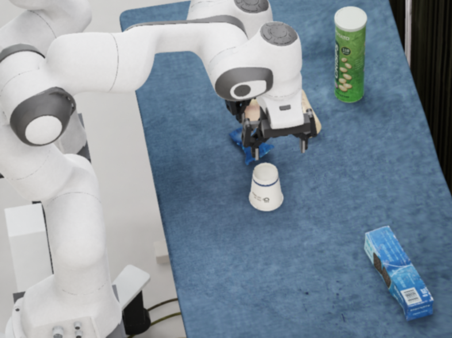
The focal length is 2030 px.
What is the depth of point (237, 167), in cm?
443.2
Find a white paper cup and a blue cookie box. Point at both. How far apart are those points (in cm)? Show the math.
White paper cup: pixel (261, 183), depth ≈ 429.7 cm
Blue cookie box: pixel (382, 251), depth ≈ 420.8 cm
Difference in the image plane ≈ 28.6 cm
Depth difference = 429.7 - 420.8 = 8.9 cm
Total distance = √(difference in the image plane² + depth difference²) = √(28.6² + 8.9²) = 30.0 cm
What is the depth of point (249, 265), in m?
4.248
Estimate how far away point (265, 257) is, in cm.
426.3
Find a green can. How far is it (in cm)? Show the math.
Position in the image: (351, 69)
Edges: (334, 63), (364, 64)
Apparent span = √((364 - 334)² + (64 - 63)²) = 30 px
True span ≈ 6.6 cm
Depth = focal length × true span / apparent span = 2030 × 6.6 / 30 = 446.6 cm
